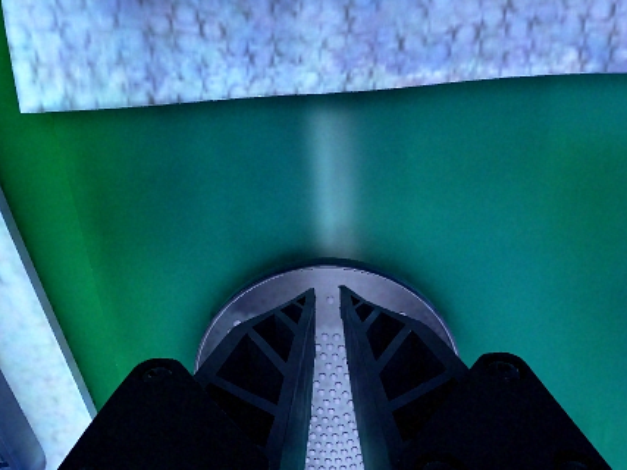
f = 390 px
depth to the spot at <46, 384>:
15.5 centimeters
viewer distance to the spot at <458, 49>:
11.3 centimeters
measured distance the spot at <31, 27> to the spot at <599, 112>:
17.4 centimeters
nearest to cam (the spot at <288, 340>|the spot at <599, 112>):
The spot at <288, 340>
depth reading for the spot at <367, 345>:
7.5 centimeters
